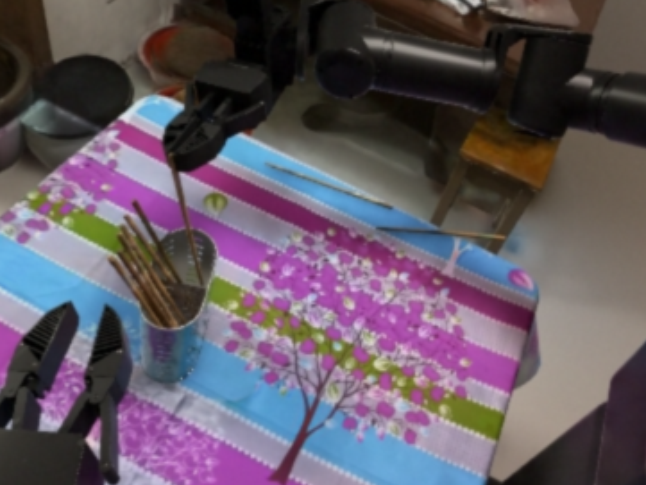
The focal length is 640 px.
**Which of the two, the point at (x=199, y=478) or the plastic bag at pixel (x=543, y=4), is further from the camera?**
plastic bag at pixel (x=543, y=4)

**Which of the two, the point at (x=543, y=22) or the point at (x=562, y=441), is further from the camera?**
point at (x=543, y=22)

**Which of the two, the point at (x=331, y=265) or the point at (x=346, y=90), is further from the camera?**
point at (x=331, y=265)

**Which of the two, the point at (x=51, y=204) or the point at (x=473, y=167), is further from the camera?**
point at (x=473, y=167)

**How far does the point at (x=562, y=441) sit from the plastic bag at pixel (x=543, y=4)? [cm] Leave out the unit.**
109.2

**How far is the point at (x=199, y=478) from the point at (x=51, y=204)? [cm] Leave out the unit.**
47.5

